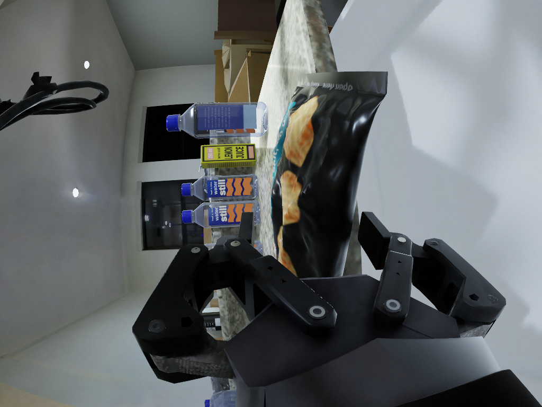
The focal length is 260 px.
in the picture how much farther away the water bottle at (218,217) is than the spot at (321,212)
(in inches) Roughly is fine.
18
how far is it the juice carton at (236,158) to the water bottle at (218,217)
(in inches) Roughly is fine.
6
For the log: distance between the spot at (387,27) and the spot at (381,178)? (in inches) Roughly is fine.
8
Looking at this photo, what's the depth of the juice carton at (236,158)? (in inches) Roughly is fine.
24
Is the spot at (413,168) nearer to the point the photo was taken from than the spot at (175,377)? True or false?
False
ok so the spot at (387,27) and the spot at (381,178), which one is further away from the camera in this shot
spot at (381,178)
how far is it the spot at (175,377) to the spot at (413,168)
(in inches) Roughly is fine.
12
